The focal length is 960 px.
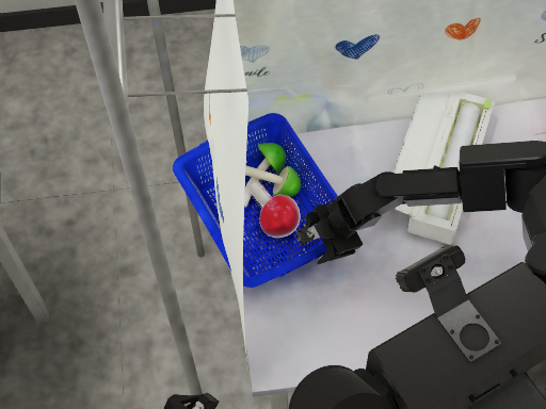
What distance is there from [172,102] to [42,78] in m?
1.17

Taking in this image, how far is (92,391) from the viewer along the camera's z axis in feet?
8.69

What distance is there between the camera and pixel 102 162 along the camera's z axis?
302.5 cm

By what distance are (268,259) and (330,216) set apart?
0.24 meters

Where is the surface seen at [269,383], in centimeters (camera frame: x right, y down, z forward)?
(-0.7, 35.1, 187.7)

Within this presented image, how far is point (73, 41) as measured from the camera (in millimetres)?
3274

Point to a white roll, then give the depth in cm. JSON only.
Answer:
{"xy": [458, 137], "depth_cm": 208.1}

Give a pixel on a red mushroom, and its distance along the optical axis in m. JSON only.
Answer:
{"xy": [286, 210], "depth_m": 1.971}

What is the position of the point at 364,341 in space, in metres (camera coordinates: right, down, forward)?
(0.182, 0.274, 1.917)

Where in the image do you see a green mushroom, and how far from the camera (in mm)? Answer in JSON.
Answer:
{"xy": [291, 179], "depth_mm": 2027}

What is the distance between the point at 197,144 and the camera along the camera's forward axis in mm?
3051

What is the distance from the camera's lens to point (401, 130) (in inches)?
85.40

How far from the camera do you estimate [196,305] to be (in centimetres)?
277.2

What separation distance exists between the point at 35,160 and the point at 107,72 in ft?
7.12

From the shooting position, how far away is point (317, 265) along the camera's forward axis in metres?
2.00

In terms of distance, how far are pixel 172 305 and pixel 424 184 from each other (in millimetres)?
552

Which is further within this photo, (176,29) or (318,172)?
(176,29)

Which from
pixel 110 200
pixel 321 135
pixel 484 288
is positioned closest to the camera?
pixel 484 288

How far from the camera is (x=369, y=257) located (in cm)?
201.1

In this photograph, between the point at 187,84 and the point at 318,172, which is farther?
the point at 187,84
